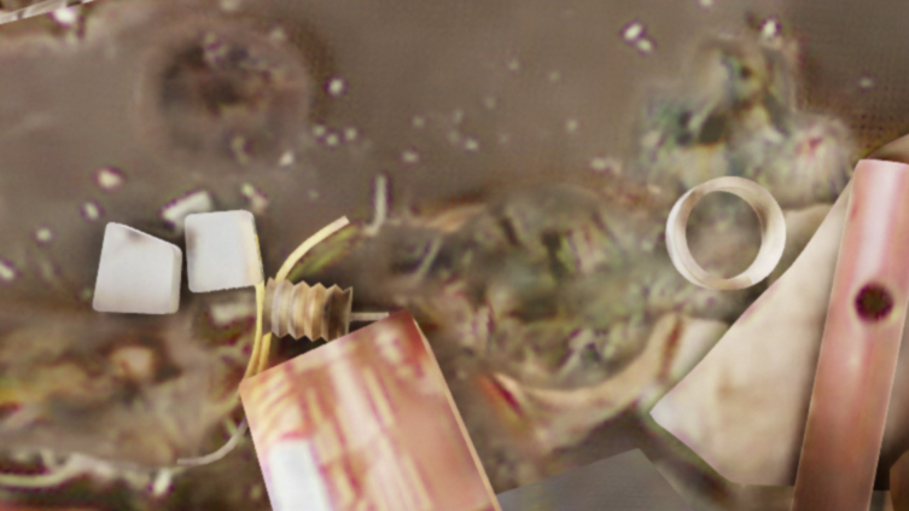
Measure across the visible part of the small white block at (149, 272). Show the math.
True size ~ 1.9 cm
Opposite edges: (99, 266), (180, 276)
Size in the image = sqrt((180 - 99)**2 + (276 - 266)**2) = 82 px
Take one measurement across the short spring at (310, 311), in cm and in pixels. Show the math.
True size ~ 2.0 cm
Opposite edges: (263, 306), (349, 316)
Size in the image = sqrt((349 - 263)**2 + (316 - 306)**2) = 87 px
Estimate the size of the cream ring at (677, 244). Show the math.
True size ~ 3.1 cm
Opposite edges: (665, 233), (785, 233)
Size in the image = 785 - 665 = 120 px
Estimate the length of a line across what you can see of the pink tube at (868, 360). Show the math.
True size ~ 1.8 cm
Opposite edges: (819, 351), (895, 366)
Size in the image = sqrt((895 - 819)**2 + (366 - 351)**2) = 77 px
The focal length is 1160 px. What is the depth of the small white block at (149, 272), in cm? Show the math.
Depth = focal length * true size / size in the image = 1160 * 1.9 / 82 = 26.9 cm
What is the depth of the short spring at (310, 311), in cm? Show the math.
Depth = focal length * true size / size in the image = 1160 * 2.0 / 87 = 26.7 cm
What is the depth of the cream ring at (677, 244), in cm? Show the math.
Depth = focal length * true size / size in the image = 1160 * 3.1 / 120 = 30.0 cm
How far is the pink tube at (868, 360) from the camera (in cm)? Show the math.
Depth = focal length * true size / size in the image = 1160 * 1.8 / 77 = 27.1 cm
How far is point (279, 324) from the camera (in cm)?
27.6
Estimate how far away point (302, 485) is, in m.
0.244
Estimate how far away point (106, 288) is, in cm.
27.4
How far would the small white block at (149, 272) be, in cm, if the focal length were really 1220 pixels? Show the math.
Depth = focal length * true size / size in the image = 1220 * 1.9 / 82 = 28.3 cm
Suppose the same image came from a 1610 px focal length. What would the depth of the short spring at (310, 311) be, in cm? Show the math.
Depth = focal length * true size / size in the image = 1610 * 2.0 / 87 = 37.0 cm
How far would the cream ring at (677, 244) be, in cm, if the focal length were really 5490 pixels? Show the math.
Depth = focal length * true size / size in the image = 5490 * 3.1 / 120 = 141.8 cm
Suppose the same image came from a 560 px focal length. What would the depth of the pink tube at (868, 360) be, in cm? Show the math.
Depth = focal length * true size / size in the image = 560 * 1.8 / 77 = 13.1 cm
